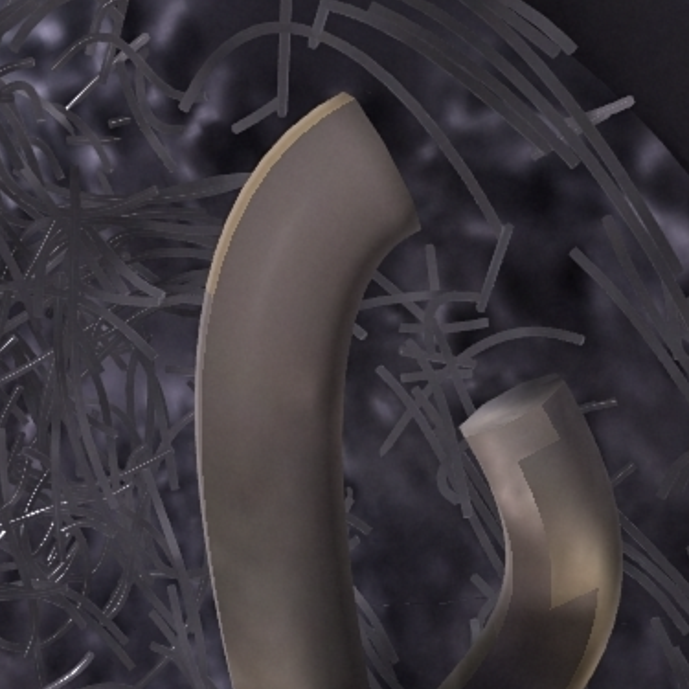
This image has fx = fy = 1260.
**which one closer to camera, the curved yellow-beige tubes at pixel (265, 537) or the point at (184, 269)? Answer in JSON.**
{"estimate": "curved yellow-beige tubes at pixel (265, 537)"}

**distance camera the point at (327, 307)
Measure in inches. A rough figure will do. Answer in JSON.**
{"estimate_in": 4}

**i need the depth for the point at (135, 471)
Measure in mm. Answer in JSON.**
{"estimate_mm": 273}

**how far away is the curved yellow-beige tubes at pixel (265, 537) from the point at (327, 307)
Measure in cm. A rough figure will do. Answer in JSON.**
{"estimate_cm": 2}

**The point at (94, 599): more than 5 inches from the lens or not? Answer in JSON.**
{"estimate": true}

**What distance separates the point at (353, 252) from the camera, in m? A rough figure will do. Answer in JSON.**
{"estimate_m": 0.09}

